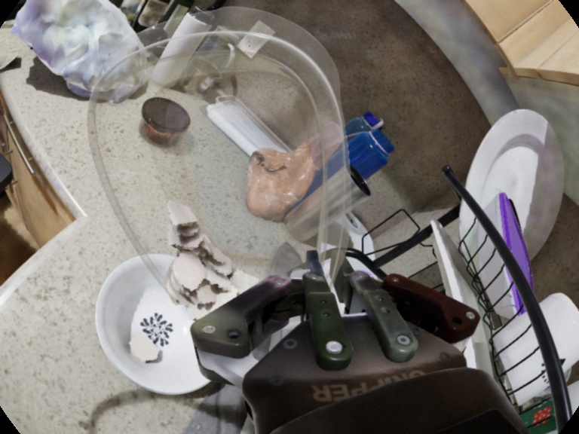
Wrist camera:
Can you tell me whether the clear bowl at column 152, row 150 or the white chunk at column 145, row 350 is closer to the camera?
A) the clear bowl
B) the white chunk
A) the clear bowl
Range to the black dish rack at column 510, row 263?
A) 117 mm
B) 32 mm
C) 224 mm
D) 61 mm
A) 117 mm
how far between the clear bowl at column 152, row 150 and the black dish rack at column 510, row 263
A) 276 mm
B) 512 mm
A) 276 mm
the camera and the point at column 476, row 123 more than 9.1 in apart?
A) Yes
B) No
A) Yes
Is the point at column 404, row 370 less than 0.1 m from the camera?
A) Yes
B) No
A) Yes
